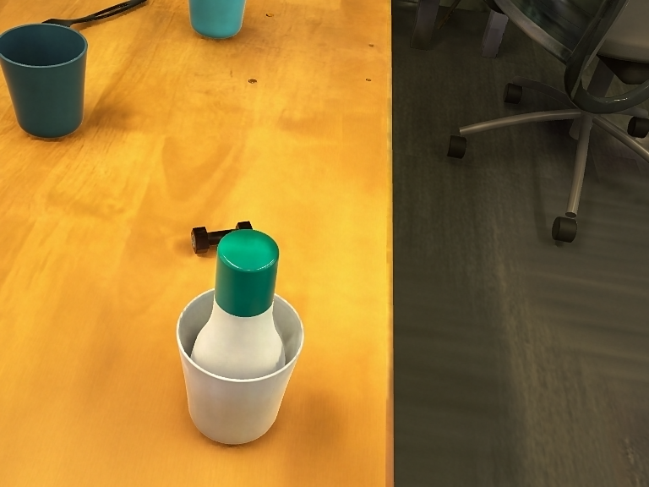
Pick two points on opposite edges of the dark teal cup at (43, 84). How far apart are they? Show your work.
Actual size: about 10.5 cm
Endpoints: (43, 23), (43, 137)
Size in the image = 137 - 23 = 114 px
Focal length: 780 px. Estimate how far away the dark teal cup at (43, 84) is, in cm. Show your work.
Distance = focal length * actual size / size in the image = 780 * 10.5 / 114 = 71.8 cm
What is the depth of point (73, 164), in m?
0.705
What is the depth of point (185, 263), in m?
0.632
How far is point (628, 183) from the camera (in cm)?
212.6
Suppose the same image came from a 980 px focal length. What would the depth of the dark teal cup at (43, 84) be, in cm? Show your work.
Distance = focal length * actual size / size in the image = 980 * 10.5 / 114 = 90.3 cm
